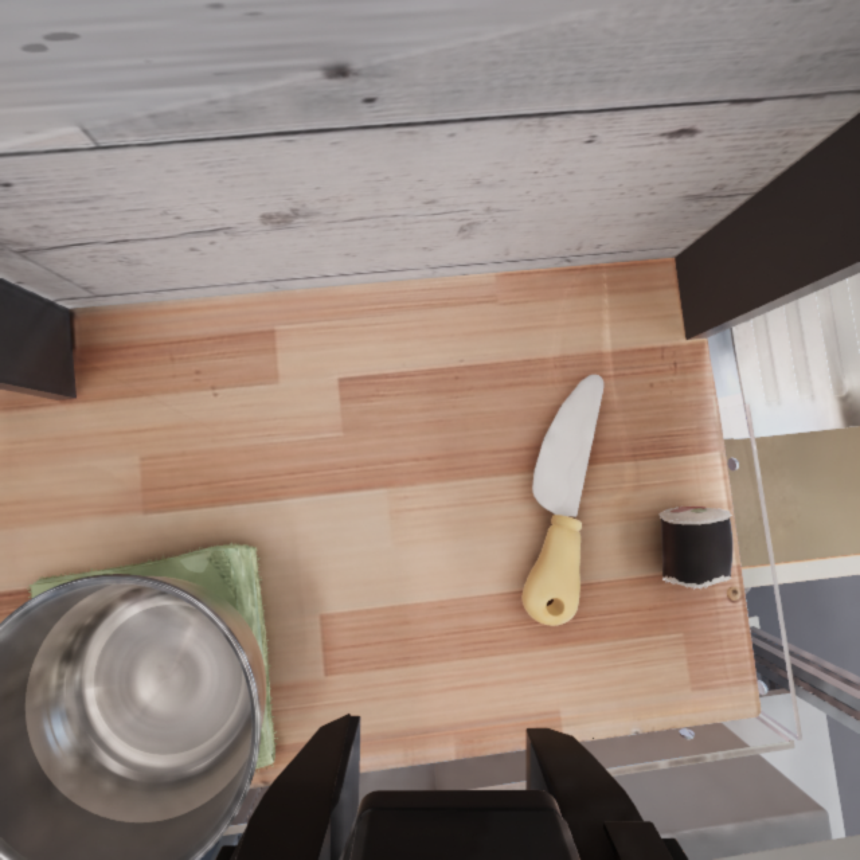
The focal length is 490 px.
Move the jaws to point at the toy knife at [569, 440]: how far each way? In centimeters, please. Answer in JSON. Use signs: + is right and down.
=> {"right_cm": 6.8, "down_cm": -8.8}
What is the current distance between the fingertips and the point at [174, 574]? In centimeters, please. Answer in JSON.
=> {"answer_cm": 17.1}
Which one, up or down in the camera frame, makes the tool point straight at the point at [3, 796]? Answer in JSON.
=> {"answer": "down"}
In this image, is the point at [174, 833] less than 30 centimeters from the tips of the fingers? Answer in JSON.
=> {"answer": true}
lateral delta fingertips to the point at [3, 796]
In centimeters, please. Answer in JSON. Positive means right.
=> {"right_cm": -17.5}
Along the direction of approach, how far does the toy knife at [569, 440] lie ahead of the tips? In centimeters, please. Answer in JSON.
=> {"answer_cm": 12.1}
